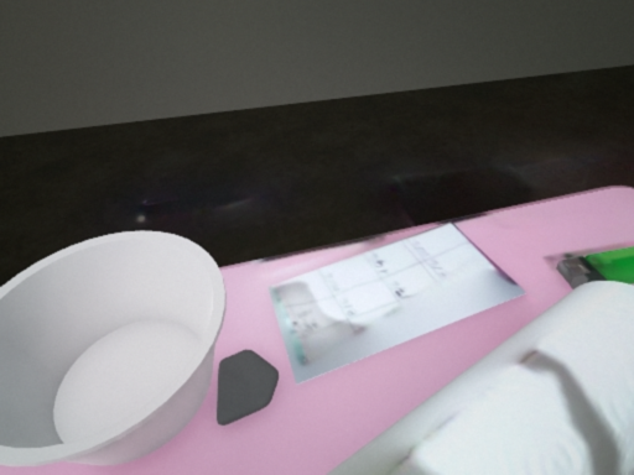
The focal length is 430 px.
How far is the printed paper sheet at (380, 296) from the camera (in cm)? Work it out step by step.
Physical size ≈ 14.8 cm
Edges: (282, 335), (486, 254)
Size in the image = √((486 − 282)² + (335 − 254)²) = 219 px
Distance = focal length × physical size / size in the image = 430 × 14.8 / 219 = 29.1 cm
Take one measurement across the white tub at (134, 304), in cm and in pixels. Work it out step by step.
Physical size ≈ 12.4 cm
Edges: (113, 234), (113, 464)
Size in the image = 464 − 234 = 230 px
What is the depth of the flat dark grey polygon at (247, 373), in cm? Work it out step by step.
Physical size ≈ 3.7 cm
Edges: (247, 350), (247, 415)
Size in the image = 415 − 350 = 65 px
Distance = focal length × physical size / size in the image = 430 × 3.7 / 65 = 24.5 cm
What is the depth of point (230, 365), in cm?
24.6
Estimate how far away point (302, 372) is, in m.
0.244
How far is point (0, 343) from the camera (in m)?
0.226
